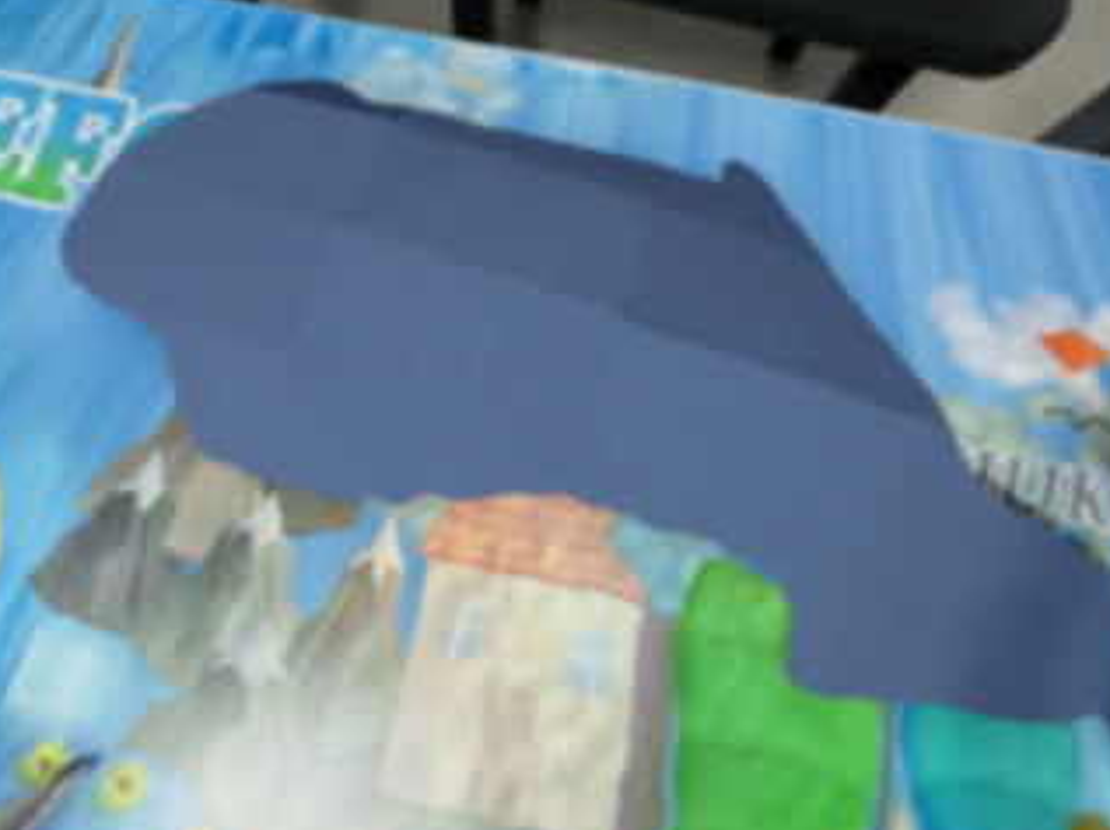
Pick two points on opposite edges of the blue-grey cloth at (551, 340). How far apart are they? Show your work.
Physical span ≈ 28.7 cm
Endpoints: (105, 168), (1060, 537)
Span in the image = √((1060 − 105)² + (537 − 168)²) = 1024 px
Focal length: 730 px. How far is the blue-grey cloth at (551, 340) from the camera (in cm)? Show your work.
Depth = focal length × physical span ÷ span in the image = 730 × 28.7 ÷ 1024 = 20.5 cm
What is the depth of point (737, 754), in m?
0.195
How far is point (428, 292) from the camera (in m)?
0.200
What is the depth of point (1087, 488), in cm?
21.4
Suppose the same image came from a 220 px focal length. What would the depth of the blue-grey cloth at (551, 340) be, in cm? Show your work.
Depth = focal length × physical span ÷ span in the image = 220 × 28.7 ÷ 1024 = 6.2 cm
